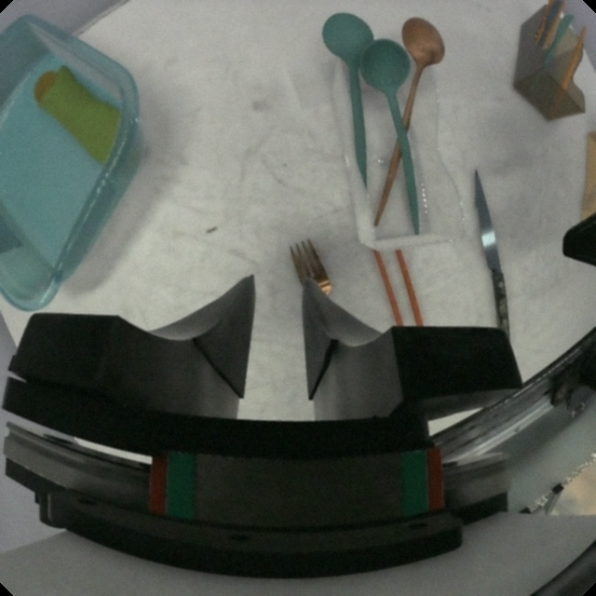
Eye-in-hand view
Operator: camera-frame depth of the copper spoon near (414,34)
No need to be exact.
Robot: around 14 centimeters
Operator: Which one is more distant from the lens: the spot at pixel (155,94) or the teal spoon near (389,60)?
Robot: the spot at pixel (155,94)
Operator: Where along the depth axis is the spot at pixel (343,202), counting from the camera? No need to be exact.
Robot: around 25 centimeters
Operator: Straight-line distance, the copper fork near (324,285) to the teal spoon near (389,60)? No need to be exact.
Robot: around 21 centimeters
